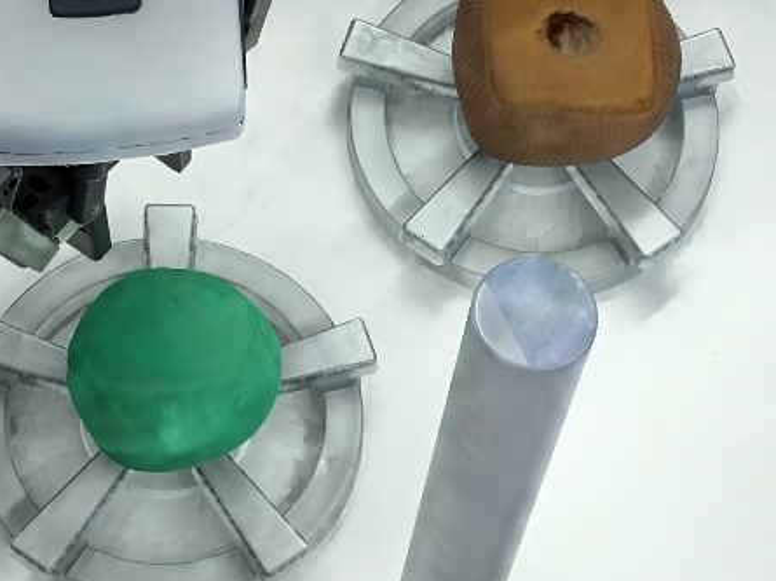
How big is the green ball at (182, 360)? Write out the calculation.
True size: about 6.8 cm
Edges: (77, 418), (266, 315)
Size in the image = sqrt((266 - 77)^2 + (418 - 315)^2) = 215 px
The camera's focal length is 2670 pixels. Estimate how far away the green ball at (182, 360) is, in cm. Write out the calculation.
Distance = focal length * true size / size in the image = 2670 * 6.8 / 215 = 84.4 cm
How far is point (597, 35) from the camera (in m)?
0.872
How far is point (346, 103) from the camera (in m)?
0.947
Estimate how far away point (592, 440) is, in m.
0.899
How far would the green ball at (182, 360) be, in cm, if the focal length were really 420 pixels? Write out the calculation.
Distance = focal length * true size / size in the image = 420 * 6.8 / 215 = 13.3 cm
